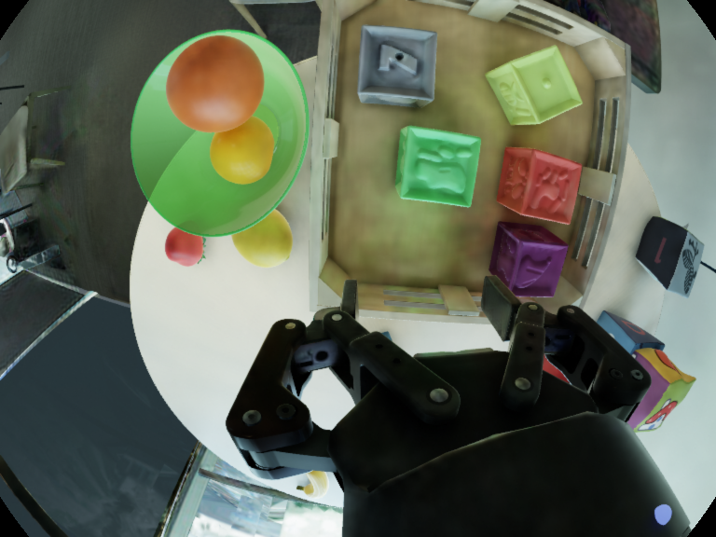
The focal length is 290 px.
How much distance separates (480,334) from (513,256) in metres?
0.126

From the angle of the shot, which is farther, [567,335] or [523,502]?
[567,335]

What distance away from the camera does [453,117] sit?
0.744ft

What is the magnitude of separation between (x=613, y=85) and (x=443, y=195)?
0.734 ft

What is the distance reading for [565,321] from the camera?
104 mm

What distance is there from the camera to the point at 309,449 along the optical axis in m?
0.069

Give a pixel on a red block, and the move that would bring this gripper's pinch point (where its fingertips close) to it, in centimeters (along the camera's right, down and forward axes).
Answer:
[543,180], offset (11.2, -8.2, 2.5)

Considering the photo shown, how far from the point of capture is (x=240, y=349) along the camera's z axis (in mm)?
354

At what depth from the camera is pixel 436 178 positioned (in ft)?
0.652

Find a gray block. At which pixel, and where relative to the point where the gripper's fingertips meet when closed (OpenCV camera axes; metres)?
(396, 82), offset (-0.010, -0.142, 0.006)

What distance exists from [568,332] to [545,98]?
18.3 centimetres

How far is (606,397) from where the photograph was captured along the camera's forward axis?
6.6 centimetres

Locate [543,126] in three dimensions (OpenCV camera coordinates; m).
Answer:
(0.180, -0.137, 0.220)

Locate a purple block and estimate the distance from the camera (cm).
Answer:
(518, 266), 22.6 cm

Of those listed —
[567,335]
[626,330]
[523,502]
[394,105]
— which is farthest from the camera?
[626,330]

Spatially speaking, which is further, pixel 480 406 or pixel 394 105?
pixel 394 105

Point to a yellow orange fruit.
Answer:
[232,160]

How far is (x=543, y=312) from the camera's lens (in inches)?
4.32

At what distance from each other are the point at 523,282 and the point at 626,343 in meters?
0.199

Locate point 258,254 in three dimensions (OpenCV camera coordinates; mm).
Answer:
(-84, -11, 238)

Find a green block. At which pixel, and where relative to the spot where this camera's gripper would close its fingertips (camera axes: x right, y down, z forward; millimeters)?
(419,161), offset (7, -87, 26)

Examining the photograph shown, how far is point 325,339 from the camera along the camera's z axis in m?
0.113
